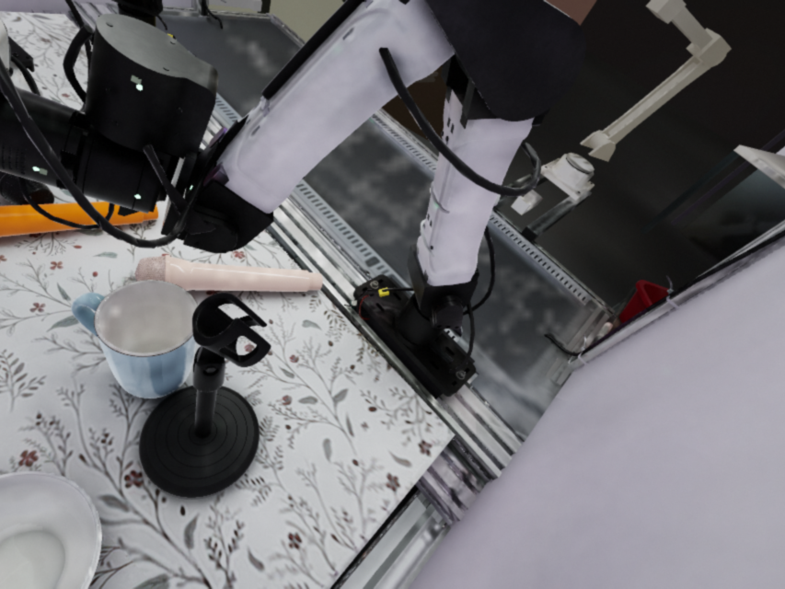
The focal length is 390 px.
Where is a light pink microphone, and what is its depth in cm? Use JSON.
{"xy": [295, 279], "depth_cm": 54.7}
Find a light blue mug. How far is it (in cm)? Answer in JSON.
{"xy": [155, 331], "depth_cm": 43.2}
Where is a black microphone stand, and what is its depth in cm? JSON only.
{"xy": [202, 421], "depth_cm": 36.0}
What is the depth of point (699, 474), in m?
0.228
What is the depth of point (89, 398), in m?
0.399
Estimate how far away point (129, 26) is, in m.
0.241
